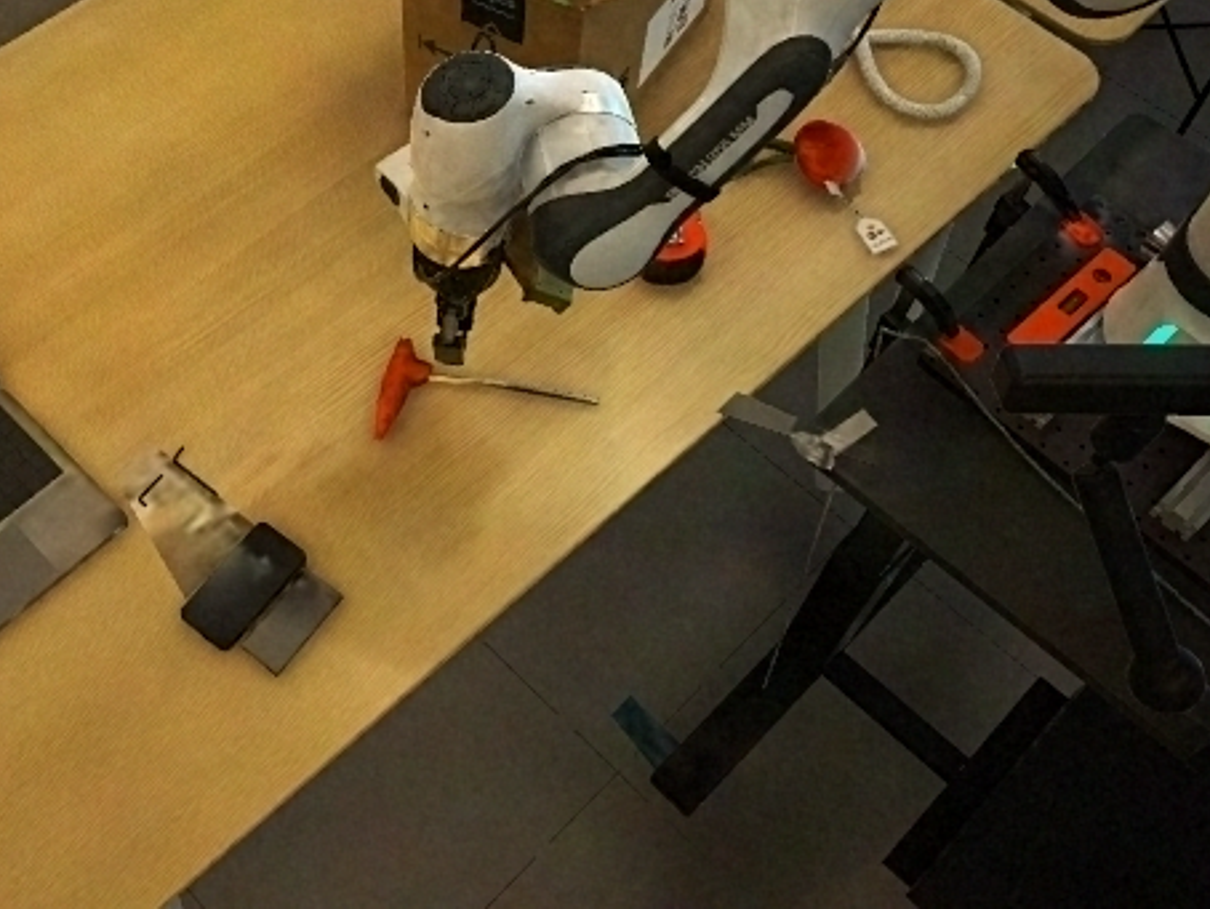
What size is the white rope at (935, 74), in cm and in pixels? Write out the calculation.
True span ≈ 13.0 cm
Opposite edges: (863, 74), (980, 74)
Span in the image = 980 - 863 = 117 px
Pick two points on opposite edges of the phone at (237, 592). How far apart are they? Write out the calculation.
True span ≈ 11.7 cm
Opposite edges: (201, 634), (286, 538)
Span in the image = √((286 - 201)² + (634 - 538)²) = 128 px
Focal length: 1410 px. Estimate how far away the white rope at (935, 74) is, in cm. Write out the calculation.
Distance from the camera = focal length × true span / span in the image = 1410 × 13.0 / 117 = 156.7 cm
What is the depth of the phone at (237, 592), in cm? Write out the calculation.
Distance from the camera = focal length × true span / span in the image = 1410 × 11.7 / 128 = 128.9 cm
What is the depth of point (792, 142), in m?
1.509
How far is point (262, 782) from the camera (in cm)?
120.4
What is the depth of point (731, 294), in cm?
145.4
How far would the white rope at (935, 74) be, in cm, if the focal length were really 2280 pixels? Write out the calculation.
Distance from the camera = focal length × true span / span in the image = 2280 × 13.0 / 117 = 253.3 cm
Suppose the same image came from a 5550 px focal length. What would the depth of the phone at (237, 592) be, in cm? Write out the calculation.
Distance from the camera = focal length × true span / span in the image = 5550 × 11.7 / 128 = 507.3 cm
